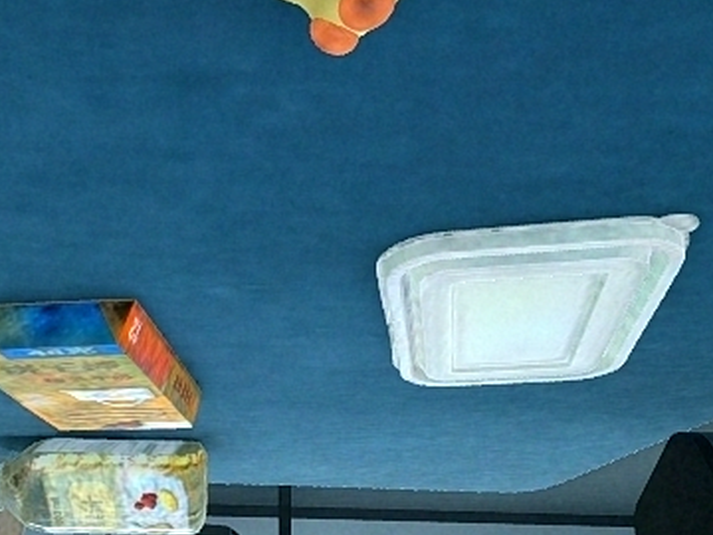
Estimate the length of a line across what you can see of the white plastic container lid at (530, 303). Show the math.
True size ≈ 12.1 cm
Opposite edges: (386, 315), (665, 293)
Size in the image = √((665 − 386)² + (315 − 293)²) = 280 px
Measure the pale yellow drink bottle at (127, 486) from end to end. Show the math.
True size ≈ 15.5 cm
Opposite edges: (0, 484), (207, 488)
Size in the image = √((207 − 0)² + (488 − 484)²) = 207 px
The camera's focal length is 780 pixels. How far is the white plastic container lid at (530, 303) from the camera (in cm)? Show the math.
Distance from the camera = focal length × true size / size in the image = 780 × 12.1 / 280 = 33.7 cm
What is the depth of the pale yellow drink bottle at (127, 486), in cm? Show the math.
Distance from the camera = focal length × true size / size in the image = 780 × 15.5 / 207 = 58.4 cm
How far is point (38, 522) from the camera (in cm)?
57.8
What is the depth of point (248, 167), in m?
0.269
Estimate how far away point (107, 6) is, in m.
0.202
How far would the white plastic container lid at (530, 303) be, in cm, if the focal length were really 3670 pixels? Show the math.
Distance from the camera = focal length × true size / size in the image = 3670 × 12.1 / 280 = 158.6 cm
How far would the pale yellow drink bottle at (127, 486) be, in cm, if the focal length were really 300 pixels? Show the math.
Distance from the camera = focal length × true size / size in the image = 300 × 15.5 / 207 = 22.5 cm
